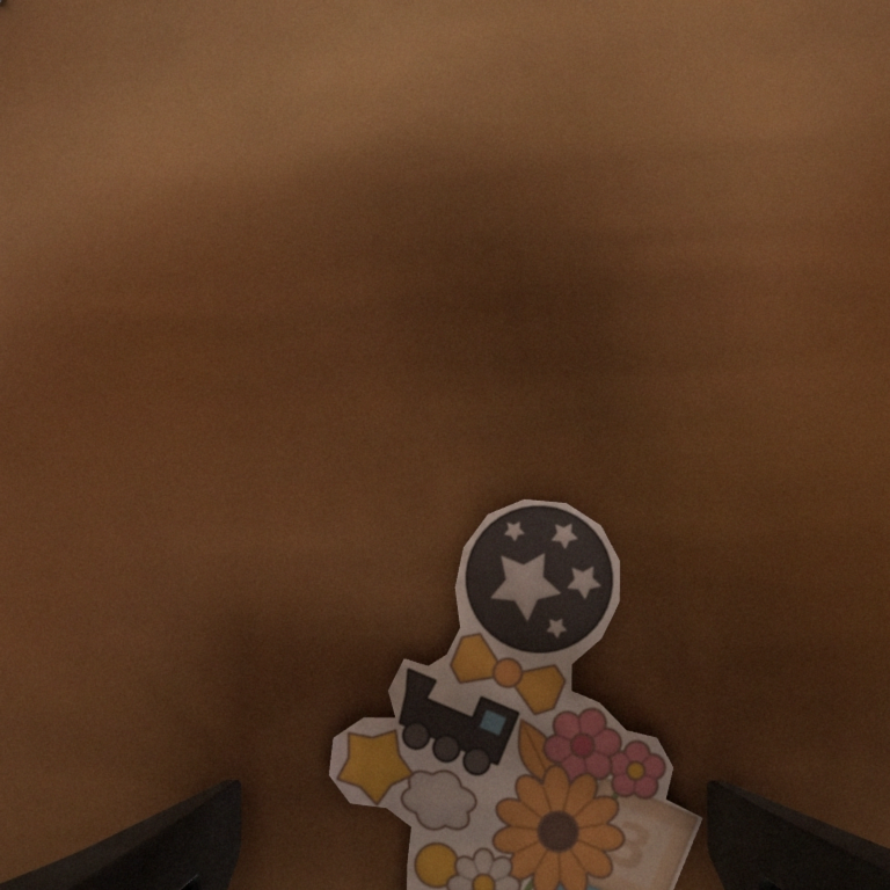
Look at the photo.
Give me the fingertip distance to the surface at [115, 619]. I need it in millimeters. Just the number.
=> 81
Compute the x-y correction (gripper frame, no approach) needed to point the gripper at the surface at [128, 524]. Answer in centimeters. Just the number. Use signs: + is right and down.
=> -7.1, -5.4
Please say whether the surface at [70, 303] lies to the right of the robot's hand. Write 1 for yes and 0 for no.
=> 0
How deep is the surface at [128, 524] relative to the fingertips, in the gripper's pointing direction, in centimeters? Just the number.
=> 0.6
